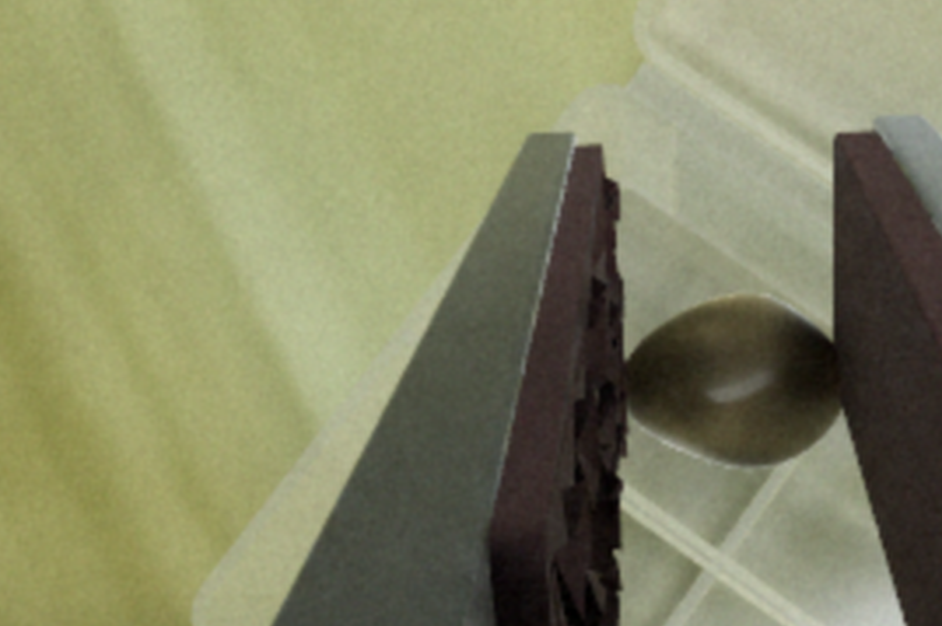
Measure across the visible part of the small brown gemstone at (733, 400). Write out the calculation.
True size ≈ 1.3 cm
Endpoints: (733, 294), (733, 468)
Size in the image = 468 - 294 = 174 px
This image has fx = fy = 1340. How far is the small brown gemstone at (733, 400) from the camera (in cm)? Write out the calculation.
Distance = focal length · true size / size in the image = 1340 · 1.3 / 174 = 10.0 cm
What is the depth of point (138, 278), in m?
0.15
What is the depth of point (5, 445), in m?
0.15
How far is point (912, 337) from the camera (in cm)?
6.6
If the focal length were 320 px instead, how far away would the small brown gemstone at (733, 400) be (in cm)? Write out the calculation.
Distance = focal length · true size / size in the image = 320 · 1.3 / 174 = 2.4 cm
